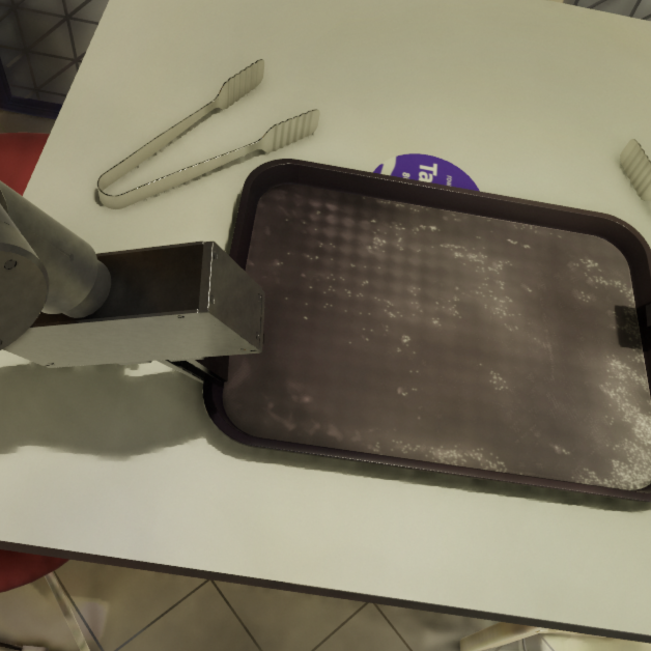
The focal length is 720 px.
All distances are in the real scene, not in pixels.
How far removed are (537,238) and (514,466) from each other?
0.832ft

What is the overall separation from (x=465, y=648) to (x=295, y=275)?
0.846m

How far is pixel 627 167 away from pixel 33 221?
26.50 inches

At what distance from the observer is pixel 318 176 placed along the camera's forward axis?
0.717 metres

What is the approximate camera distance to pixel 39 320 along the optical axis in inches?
16.75

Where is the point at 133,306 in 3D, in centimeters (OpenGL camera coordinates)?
(-11.0, 1.1, -41.0)

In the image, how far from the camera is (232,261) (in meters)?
0.433

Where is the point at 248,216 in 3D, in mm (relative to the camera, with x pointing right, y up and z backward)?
(-73, 103, -676)

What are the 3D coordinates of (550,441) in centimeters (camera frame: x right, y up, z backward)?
(19.4, -9.9, -61.6)

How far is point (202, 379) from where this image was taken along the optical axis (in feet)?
1.911

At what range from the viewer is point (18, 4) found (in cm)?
147.8

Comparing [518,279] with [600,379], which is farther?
[518,279]

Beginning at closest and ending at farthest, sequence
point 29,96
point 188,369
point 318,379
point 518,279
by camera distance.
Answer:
point 188,369 → point 318,379 → point 518,279 → point 29,96

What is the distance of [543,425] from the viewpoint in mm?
622

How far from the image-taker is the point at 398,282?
678 mm

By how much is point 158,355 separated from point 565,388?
37.0cm

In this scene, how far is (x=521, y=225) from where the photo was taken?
739 mm

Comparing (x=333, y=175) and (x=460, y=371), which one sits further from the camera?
(x=333, y=175)

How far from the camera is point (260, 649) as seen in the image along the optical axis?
3.905 feet

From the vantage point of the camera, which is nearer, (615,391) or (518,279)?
(615,391)

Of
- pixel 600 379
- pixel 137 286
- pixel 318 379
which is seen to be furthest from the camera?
pixel 600 379

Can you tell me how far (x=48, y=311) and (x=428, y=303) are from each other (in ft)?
1.223

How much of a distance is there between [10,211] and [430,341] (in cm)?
40.3
